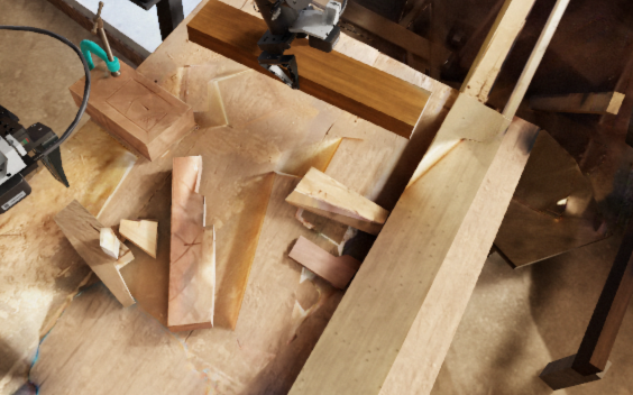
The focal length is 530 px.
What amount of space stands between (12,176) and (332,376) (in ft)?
1.617

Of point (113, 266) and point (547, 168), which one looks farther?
point (547, 168)

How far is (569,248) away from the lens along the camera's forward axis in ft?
5.686

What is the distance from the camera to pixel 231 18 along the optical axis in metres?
0.967

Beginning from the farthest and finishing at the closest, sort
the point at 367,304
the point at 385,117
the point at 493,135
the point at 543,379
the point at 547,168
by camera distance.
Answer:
the point at 547,168
the point at 543,379
the point at 493,135
the point at 385,117
the point at 367,304

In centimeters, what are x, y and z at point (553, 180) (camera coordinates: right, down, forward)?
(81.4, -6.0, 184.6)

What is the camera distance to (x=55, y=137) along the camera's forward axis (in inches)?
23.55

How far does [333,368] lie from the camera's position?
0.773 meters

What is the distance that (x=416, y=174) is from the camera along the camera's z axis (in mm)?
937

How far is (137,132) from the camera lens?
0.917 m

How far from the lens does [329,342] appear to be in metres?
0.788

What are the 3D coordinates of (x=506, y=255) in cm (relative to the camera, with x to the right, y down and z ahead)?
(59.9, 18.2, 169.6)

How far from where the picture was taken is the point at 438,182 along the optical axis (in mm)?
935

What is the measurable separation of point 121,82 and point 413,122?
0.529 metres

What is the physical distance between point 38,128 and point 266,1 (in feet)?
1.325

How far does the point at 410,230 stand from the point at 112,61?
0.599 m

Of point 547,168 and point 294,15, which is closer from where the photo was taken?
point 294,15
